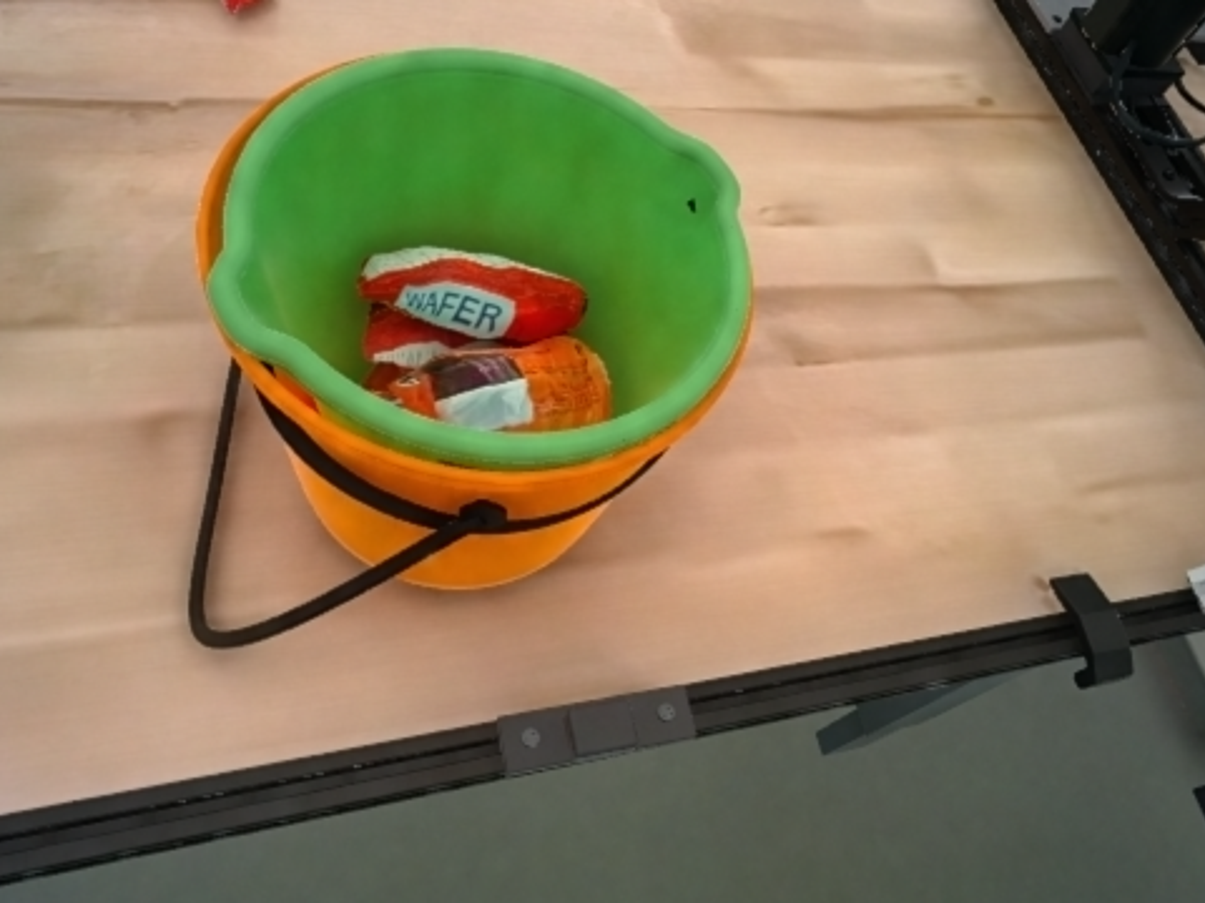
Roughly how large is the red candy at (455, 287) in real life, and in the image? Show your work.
Actual span ≈ 8.6 cm
Edge pixels: (364, 260), (579, 324)
Span in the image = √((579 - 364)² + (324 - 260)²) = 224 px
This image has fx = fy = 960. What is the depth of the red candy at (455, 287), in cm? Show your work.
Depth = focal length × actual span / span in the image = 960 × 8.6 / 224 = 36.9 cm
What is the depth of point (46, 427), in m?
0.383
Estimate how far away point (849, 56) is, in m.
0.636
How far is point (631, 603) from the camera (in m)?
0.408
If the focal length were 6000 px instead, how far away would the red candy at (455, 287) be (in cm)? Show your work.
Depth = focal length × actual span / span in the image = 6000 × 8.6 / 224 = 230.4 cm
